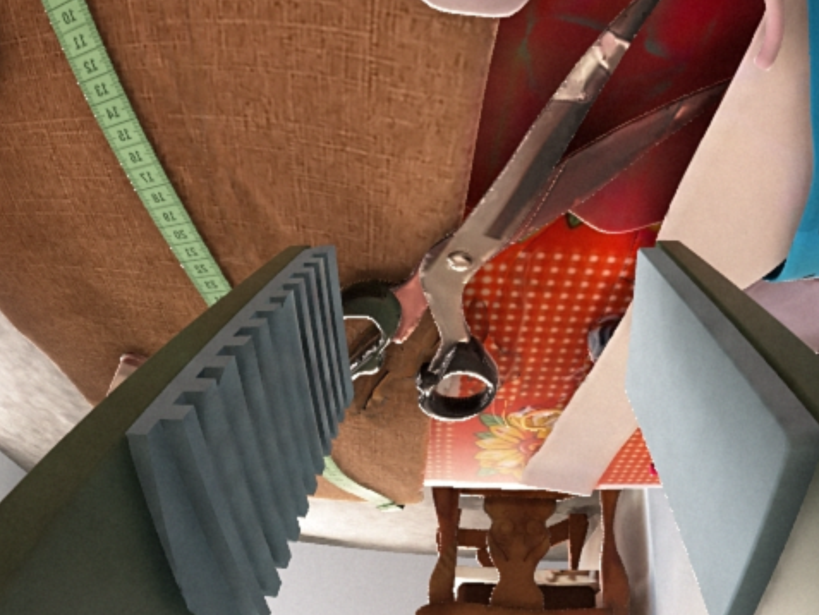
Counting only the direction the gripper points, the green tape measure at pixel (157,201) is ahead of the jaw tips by 119 millimetres.
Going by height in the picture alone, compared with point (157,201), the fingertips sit lower.
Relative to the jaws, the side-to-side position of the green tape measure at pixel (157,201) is 129 millimetres to the left.
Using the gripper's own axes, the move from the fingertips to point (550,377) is 32 millimetres to the right, 114 millimetres down and 188 millimetres forward.
